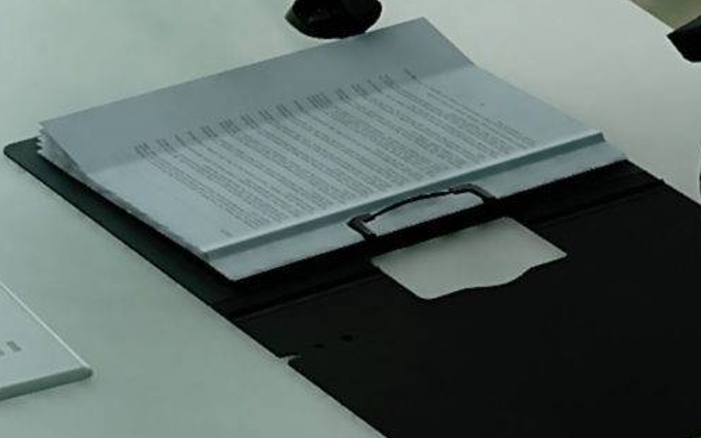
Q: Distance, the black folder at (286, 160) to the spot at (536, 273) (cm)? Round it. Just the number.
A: 19
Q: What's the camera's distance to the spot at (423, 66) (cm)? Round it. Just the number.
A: 259
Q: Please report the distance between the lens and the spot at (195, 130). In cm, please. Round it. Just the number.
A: 249
